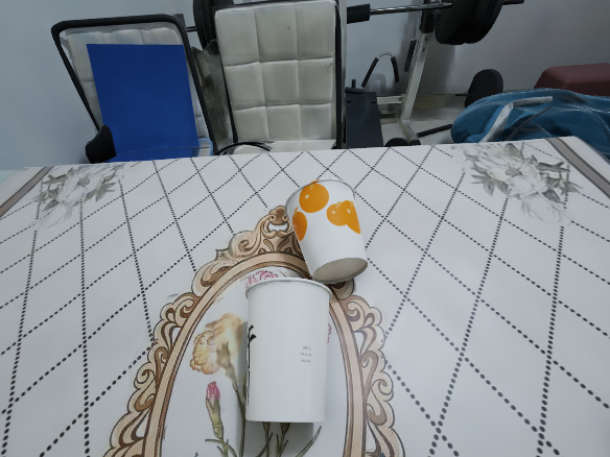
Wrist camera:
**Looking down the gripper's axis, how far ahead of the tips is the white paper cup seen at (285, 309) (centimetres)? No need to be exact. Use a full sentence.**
Ignoring sideways offset, the white paper cup seen at (285, 309) is ahead of the fingertips along the tool axis by 6cm.

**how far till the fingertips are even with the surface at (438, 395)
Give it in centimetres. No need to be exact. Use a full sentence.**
The approach-axis offset between the TCP and the surface at (438, 395) is 8cm.

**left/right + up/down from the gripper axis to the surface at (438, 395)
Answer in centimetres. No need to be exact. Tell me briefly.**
It's 11cm to the right and 3cm down.

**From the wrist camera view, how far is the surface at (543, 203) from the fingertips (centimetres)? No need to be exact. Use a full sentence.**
From the fingertips, the distance to the surface at (543, 203) comes to 40cm.

